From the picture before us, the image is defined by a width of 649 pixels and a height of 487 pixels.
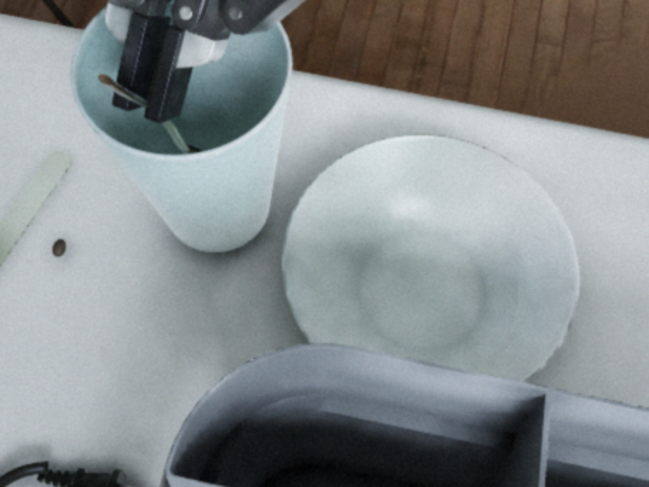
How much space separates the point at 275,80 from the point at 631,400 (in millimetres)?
234

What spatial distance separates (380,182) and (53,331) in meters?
0.185

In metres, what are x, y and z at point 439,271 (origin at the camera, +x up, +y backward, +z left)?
(-0.014, -0.424, -0.060)

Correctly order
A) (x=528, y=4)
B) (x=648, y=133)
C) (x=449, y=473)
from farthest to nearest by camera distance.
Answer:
(x=528, y=4) > (x=648, y=133) > (x=449, y=473)

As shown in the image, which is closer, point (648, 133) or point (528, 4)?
point (648, 133)

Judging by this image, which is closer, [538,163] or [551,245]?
[551,245]

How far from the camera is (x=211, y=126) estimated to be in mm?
425

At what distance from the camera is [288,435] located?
0.987 ft

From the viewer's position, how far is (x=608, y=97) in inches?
62.03

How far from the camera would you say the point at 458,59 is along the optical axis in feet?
5.287

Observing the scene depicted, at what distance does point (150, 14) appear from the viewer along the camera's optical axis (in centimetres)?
30.5

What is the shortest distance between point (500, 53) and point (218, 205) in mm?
1369

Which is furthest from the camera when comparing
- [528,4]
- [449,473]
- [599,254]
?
[528,4]

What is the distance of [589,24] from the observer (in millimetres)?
1649

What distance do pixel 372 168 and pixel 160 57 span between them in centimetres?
14.7

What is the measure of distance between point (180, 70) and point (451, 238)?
184 mm

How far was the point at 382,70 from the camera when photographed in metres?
1.599

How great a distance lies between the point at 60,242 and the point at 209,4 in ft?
0.608

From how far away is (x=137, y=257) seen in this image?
0.431m

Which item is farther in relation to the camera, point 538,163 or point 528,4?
point 528,4

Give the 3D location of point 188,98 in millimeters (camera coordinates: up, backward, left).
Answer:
(73, -404, 68)

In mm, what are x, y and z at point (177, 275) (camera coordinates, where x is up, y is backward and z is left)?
(-17, -427, 78)

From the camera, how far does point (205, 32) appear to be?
0.300m
